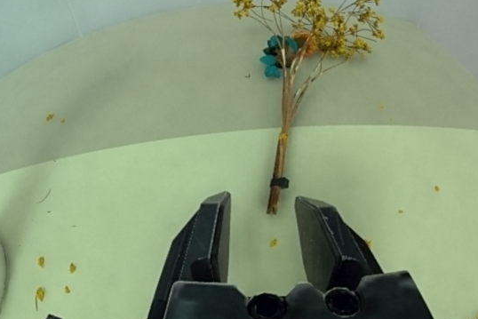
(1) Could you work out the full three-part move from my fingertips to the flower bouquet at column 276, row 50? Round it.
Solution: 2 cm to the right, 7 cm up and 15 cm forward
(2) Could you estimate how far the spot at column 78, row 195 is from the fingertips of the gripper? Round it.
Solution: 14 cm
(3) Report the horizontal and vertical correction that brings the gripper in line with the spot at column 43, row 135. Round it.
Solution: 23 cm to the left and 2 cm up
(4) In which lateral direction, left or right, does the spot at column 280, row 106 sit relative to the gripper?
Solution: right
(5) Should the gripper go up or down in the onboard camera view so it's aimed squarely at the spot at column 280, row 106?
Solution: up
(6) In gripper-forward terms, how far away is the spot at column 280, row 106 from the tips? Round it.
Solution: 11 cm
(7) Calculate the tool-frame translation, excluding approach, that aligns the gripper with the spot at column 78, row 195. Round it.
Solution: 14 cm to the left and 2 cm down
